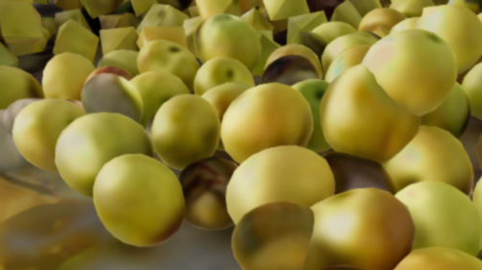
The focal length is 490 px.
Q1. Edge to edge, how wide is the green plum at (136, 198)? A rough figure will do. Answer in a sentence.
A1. I'd estimate 4 centimetres.

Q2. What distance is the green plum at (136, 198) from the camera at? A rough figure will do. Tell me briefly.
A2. Around 19 centimetres.

